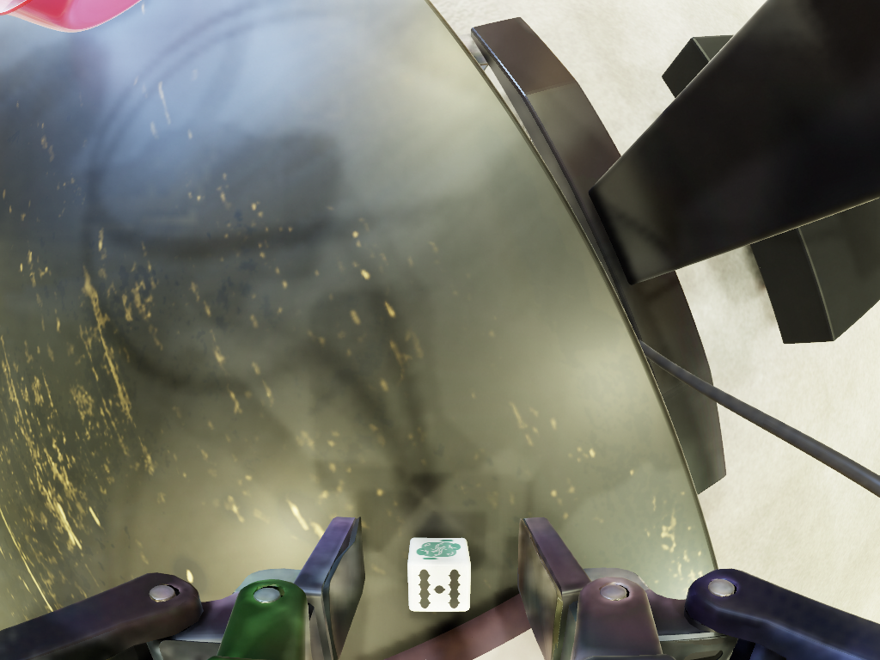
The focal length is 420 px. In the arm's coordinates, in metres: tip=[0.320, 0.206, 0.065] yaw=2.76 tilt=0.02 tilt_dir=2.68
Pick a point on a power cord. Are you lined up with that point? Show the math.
Power cord: at (830, 461)
Spot straight below the gripper: (440, 538)
Gap right in the picture ≈ 0.156 m
Gap up in the picture ≈ 0.006 m
Picture right, in the arm's axes = (cos(yaw), sin(yaw)) = (cos(2.76), sin(2.76)) = (-0.928, 0.372)
Picture up, in the arm's axes = (-sin(yaw), cos(yaw)) = (-0.372, -0.928)
Move = gap right × picture right + gap up × picture up = 0.156 × (-0.928, 0.372) + 0.006 × (-0.372, -0.928) = (-0.147, 0.052) m
Goal = tip + move = (0.320, 0.206) + (-0.147, 0.052) = (0.173, 0.258) m
Length of the move = √((-0.147)² + 0.052²) = 0.156 m
Lined up (within 0.02 m)? 0.156 ≥ 0.02, so no
